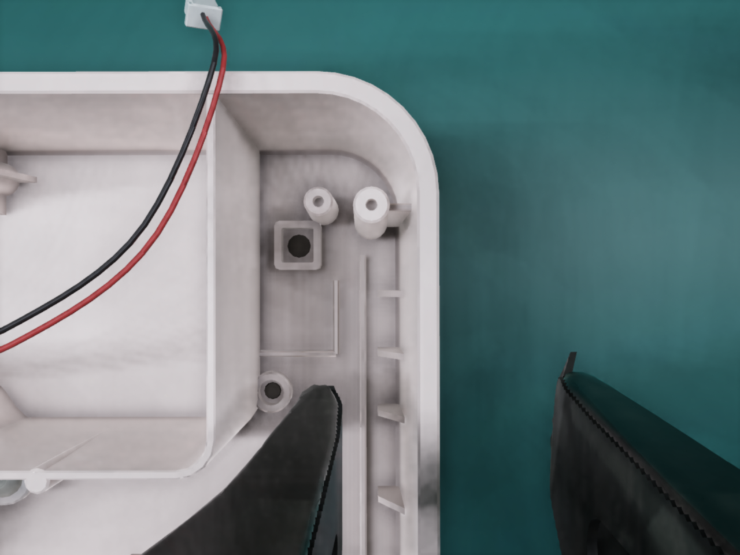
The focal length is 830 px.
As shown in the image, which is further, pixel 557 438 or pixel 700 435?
pixel 700 435

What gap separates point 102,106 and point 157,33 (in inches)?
1.77

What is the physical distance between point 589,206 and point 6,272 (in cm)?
9.6

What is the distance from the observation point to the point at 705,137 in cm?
14.2

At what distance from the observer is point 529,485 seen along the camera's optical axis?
0.141m

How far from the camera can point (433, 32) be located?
0.465ft

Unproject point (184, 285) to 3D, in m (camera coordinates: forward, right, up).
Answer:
(0.132, -0.030, -0.001)

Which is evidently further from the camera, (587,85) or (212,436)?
(587,85)

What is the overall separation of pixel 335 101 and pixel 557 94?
57 millimetres

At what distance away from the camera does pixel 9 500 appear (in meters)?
0.120

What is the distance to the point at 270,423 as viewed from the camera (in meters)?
0.132

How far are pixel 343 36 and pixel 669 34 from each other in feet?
0.181

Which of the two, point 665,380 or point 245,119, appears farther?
point 665,380

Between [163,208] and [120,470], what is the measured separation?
0.162 feet

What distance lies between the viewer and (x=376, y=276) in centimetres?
13.3

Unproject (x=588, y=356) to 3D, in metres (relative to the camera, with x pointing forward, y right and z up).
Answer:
(0.141, 0.037, -0.013)

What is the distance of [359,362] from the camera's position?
0.435 ft

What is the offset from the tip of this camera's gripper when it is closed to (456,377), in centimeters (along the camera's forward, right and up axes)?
(3.7, 0.5, 0.1)

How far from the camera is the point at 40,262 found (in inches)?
5.22

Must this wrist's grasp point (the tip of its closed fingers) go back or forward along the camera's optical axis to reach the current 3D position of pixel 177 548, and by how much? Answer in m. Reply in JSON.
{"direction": "back", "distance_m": 0.047}

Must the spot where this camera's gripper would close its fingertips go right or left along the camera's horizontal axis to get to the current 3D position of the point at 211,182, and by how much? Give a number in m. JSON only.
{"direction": "left", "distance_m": 0.028}

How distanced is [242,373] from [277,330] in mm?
18

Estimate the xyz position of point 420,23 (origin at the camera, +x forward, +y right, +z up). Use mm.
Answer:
(142, 9, 43)

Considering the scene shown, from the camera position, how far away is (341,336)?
0.435 feet

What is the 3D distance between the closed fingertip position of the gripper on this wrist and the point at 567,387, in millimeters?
16
